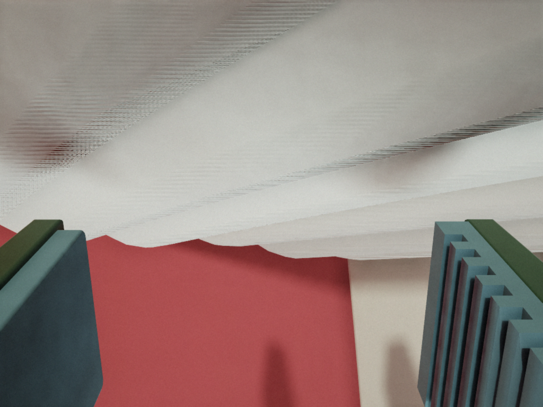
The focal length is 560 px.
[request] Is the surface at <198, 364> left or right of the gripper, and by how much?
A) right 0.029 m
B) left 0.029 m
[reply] B
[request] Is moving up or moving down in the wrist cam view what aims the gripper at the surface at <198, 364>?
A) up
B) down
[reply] B
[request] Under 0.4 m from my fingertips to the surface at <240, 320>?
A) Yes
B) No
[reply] A
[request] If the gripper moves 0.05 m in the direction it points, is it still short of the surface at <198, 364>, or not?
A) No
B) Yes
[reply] B
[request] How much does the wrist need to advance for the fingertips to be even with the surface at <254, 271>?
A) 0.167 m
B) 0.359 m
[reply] A
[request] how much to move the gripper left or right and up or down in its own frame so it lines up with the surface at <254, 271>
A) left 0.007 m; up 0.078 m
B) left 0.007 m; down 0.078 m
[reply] B
